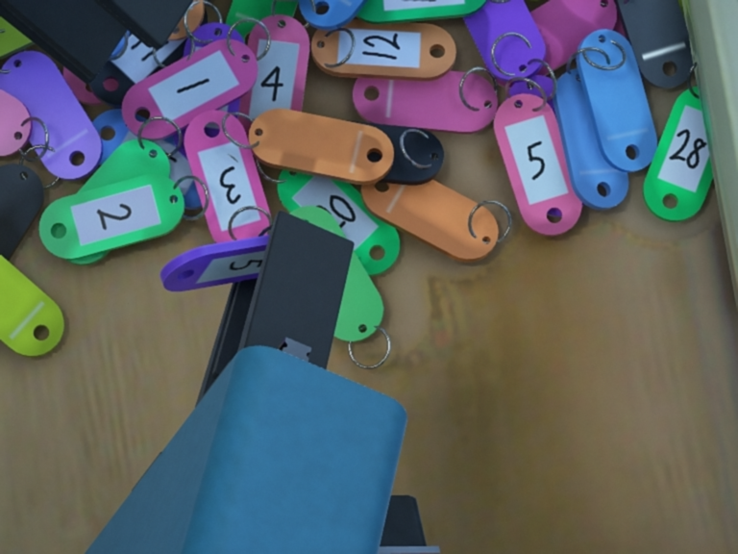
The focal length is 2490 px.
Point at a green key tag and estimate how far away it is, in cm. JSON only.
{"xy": [97, 221], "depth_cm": 83.3}
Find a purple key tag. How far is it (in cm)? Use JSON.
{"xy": [242, 267], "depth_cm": 71.1}
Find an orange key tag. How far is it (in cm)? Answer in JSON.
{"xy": [303, 134], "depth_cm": 83.9}
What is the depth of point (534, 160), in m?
0.840
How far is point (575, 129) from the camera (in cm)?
84.0
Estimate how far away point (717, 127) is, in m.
0.830
